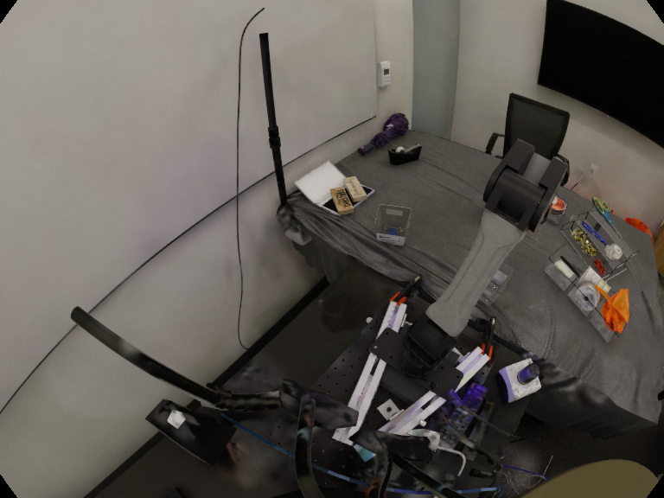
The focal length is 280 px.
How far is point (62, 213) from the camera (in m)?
0.43
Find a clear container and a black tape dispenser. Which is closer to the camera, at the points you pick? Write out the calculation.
Clear container: at (396, 237), depth ≈ 77.4 cm
Black tape dispenser: at (409, 157), depth ≈ 111.6 cm
Compare the depths: 77.4 < 111.6
Closer to the camera: clear container
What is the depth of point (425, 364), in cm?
43.7
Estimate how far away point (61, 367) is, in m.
0.51
